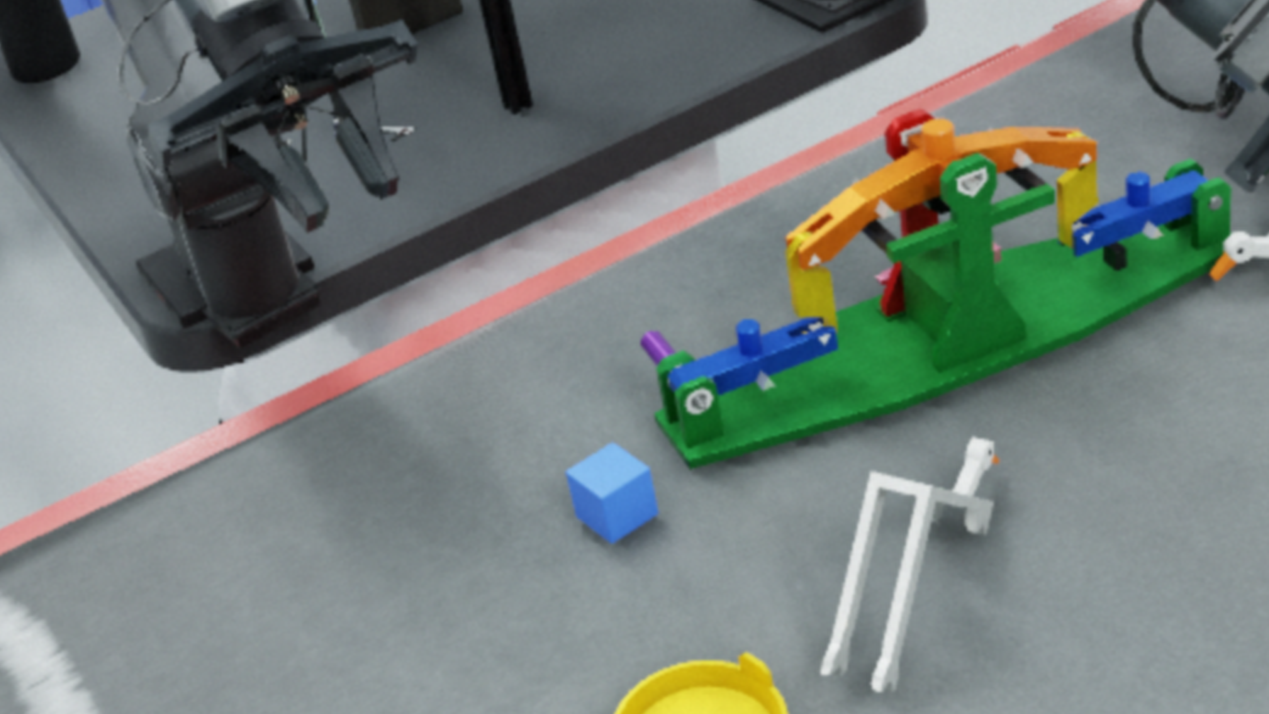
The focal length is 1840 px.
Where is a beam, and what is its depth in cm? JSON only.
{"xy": [863, 198], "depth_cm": 106.0}
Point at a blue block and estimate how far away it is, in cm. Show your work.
Pixel: (605, 483)
Endpoints: (589, 455), (635, 528)
Apparent span = sqrt((635 - 589)^2 + (528 - 455)^2) = 86 px
Actual span: about 4.9 cm
Distance = focal length * actual span / apparent span = 1840 * 4.9 / 86 = 104.8 cm
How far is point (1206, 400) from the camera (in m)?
1.061
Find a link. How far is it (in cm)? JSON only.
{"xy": [809, 281], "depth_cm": 108.0}
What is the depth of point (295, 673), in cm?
102.0
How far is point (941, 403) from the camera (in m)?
1.104
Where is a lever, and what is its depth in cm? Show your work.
Pixel: (783, 342)
Endpoints: (691, 361), (837, 345)
Apparent span = sqrt((837 - 691)^2 + (361 - 345)^2) = 147 px
Actual span: about 8.8 cm
Distance = focal length * actual span / apparent span = 1840 * 8.8 / 147 = 110.1 cm
